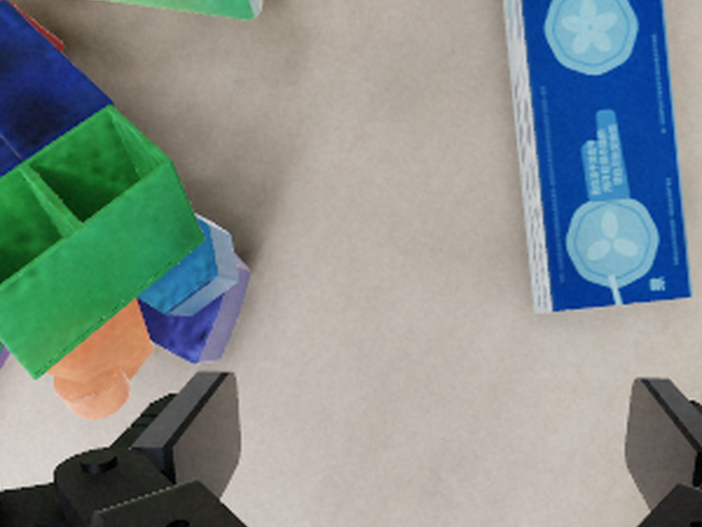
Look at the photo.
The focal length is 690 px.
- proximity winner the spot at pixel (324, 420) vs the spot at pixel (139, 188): The spot at pixel (139, 188)
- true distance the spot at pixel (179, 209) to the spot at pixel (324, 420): 12.1cm
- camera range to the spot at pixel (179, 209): 21.6cm
